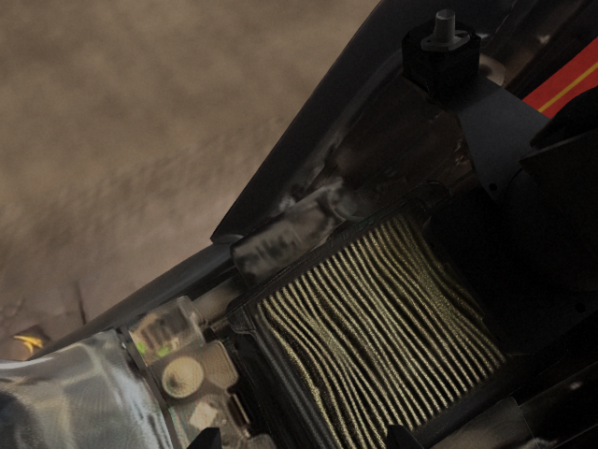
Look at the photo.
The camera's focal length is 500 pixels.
the spot at pixel (273, 158) z-depth	40.2 cm
depth to the spot at pixel (593, 338)	34.7 cm
the spot at pixel (376, 425) range from camera	27.6 cm
the spot at pixel (488, 124) distance to camera	21.1 cm
the spot at pixel (293, 242) distance from viewpoint	34.5 cm
the spot at pixel (526, 18) depth value	33.3 cm
the spot at pixel (408, 183) depth	36.5 cm
